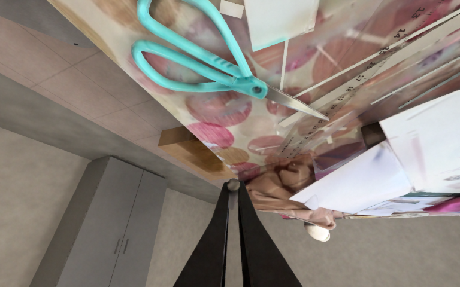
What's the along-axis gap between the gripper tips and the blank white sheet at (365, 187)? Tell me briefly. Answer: Still 2.6 inches.
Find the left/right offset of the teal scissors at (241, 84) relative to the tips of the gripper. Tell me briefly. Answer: It comes to 0.2 inches right.
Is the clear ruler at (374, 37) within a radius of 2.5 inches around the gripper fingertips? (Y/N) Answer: N
